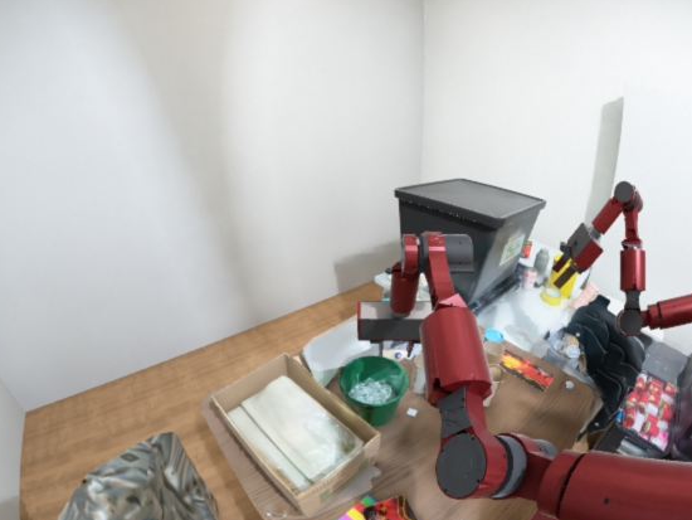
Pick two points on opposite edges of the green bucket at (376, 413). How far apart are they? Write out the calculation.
Physical size ≈ 15.2 cm
Opposite edges: (340, 372), (400, 402)
Size in pixels = √((400 - 340)² + (402 - 372)²) = 67 px
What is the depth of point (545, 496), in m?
0.18
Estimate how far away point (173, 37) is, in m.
1.15
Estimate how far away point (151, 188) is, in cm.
144.6
